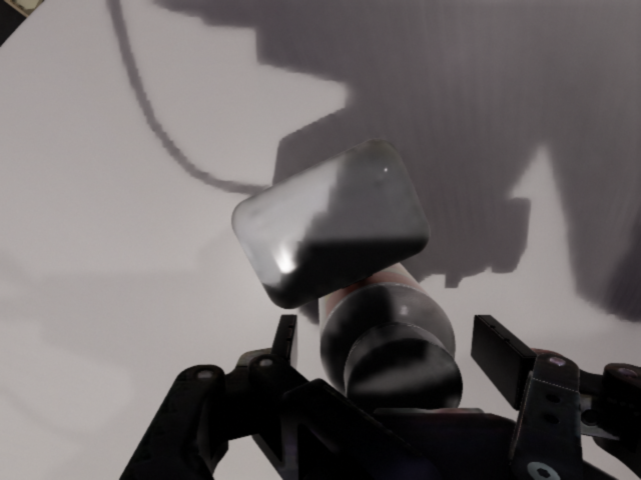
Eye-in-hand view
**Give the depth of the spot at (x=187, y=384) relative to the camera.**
3.9 inches

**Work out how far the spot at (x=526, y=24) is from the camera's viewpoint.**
7.1 inches

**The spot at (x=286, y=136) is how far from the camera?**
7.5 inches

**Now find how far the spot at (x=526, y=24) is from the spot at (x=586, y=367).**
8.3 inches

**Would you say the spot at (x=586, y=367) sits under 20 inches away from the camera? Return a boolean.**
true

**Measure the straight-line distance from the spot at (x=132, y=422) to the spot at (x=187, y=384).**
6.7 inches

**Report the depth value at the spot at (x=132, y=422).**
8.8 inches

